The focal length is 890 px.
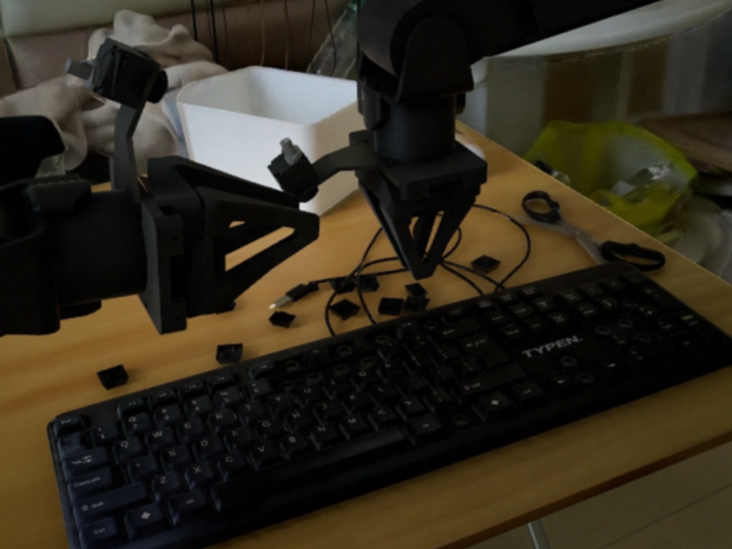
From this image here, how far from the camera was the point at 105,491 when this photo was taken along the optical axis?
1.599 ft

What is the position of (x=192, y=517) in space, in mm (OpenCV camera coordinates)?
(-92, 129, 472)

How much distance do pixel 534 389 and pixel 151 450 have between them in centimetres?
23.4

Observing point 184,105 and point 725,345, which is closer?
point 725,345

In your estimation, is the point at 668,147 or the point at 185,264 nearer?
the point at 185,264

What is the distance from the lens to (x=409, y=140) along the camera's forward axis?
1.959ft

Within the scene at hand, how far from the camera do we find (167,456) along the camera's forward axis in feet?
1.663

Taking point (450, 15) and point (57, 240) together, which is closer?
point (57, 240)

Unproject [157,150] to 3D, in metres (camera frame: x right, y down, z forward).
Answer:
(-0.247, -0.147, 1.051)

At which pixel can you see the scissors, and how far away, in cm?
[608, 253], 71.4 cm

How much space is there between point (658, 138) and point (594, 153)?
0.343 ft

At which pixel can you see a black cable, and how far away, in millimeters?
(502, 282), 685 millimeters

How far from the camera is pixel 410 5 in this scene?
1.811 ft

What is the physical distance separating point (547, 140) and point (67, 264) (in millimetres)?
1076

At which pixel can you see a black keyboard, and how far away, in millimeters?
(118, 482), 490 millimeters

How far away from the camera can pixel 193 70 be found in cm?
106.4

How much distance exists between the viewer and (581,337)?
0.603 metres

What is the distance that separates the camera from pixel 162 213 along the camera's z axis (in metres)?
0.430

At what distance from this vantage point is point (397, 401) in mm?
549

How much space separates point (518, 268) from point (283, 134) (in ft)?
0.764
